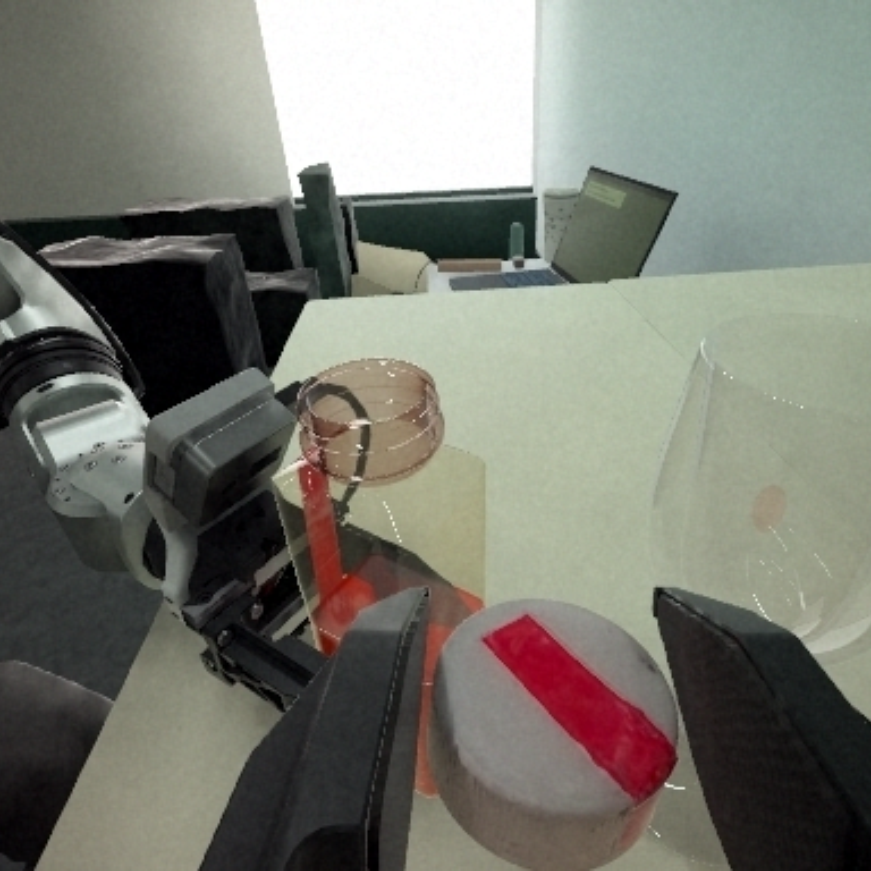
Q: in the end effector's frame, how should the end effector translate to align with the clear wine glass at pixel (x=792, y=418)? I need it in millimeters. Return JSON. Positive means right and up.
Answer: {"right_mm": 50, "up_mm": 28}
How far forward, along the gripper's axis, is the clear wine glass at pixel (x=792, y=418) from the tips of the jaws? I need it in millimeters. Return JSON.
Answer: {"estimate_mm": 20}
